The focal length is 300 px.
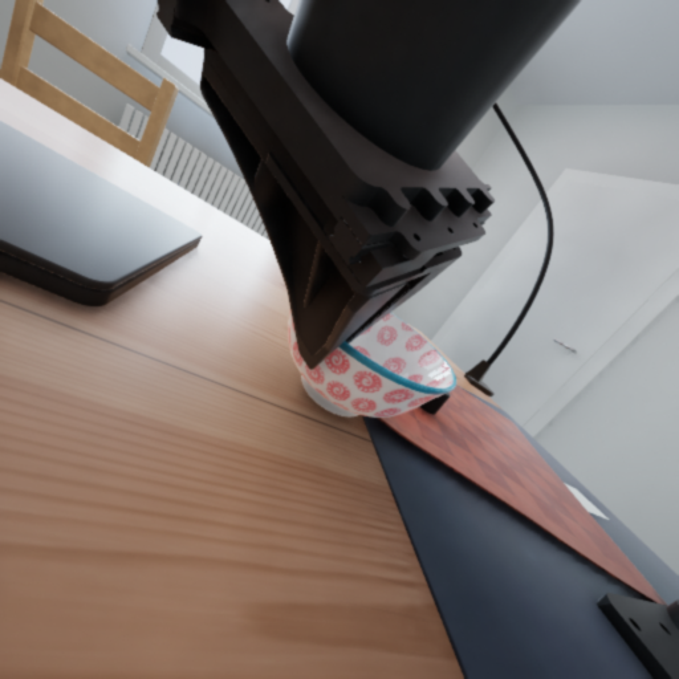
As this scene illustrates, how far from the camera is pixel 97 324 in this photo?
0.457 feet

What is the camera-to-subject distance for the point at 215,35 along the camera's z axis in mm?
77

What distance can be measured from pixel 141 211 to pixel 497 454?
412 mm

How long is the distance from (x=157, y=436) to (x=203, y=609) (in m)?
0.056

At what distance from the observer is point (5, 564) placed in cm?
6.3

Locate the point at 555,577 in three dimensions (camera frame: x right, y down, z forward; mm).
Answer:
(126, 140, 175)

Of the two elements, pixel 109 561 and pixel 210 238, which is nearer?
pixel 109 561

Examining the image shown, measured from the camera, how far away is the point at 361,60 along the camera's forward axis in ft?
0.212

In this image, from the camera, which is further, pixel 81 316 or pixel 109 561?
pixel 81 316

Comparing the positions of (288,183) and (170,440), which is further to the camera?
(170,440)

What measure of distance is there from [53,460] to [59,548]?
2.5 cm

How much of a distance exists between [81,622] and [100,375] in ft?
0.264

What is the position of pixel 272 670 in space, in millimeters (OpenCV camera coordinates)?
(-16, 81, 73)

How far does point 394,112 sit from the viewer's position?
7.0cm

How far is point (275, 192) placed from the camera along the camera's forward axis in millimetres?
111

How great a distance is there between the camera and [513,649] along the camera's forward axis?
4.57 inches

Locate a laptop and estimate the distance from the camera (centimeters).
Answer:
[57,251], 14.3 centimeters

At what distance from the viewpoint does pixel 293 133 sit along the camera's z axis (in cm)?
7.0
